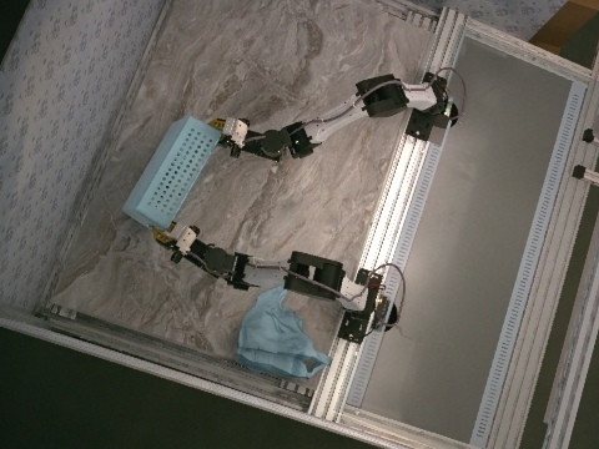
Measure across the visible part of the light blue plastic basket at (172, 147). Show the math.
True span ≈ 29.3 cm
Edge pixels: (142, 223), (201, 121)
Span in the image = sqrt((201 - 142)^2 + (223 - 121)^2) = 118 px
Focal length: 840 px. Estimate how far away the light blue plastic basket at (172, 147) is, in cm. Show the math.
Depth = focal length * true span / span in the image = 840 * 29.3 / 118 = 208.6 cm
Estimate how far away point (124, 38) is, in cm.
203.7
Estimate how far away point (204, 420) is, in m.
2.91
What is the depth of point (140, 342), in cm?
221.0
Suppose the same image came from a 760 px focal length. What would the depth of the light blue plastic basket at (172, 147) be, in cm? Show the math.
Depth = focal length * true span / span in the image = 760 * 29.3 / 118 = 188.7 cm
